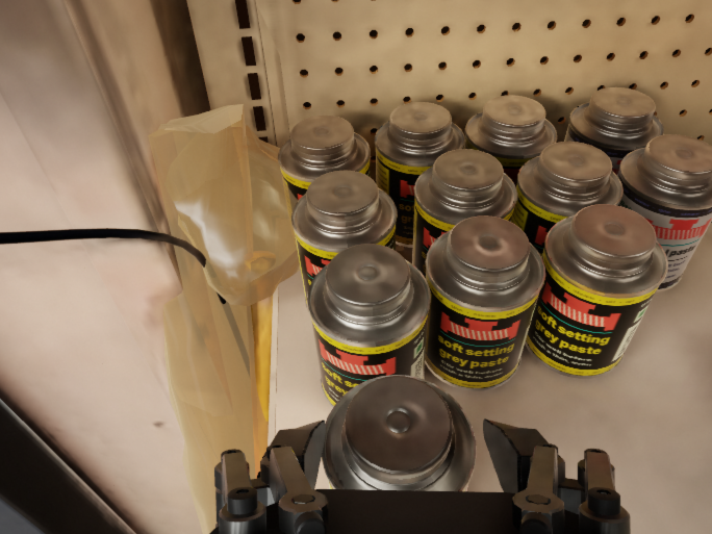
Between the point at <402, 3> and the dark label can @ <509, 271>, the one lying at greater depth is the point at <402, 3>.
In camera coordinates, the point at <104, 68> has a depth of 29.3cm.
The point at <355, 17> appears at a camera distance of 37.0cm.
The depth of the point at <135, 259> is 37.3cm.
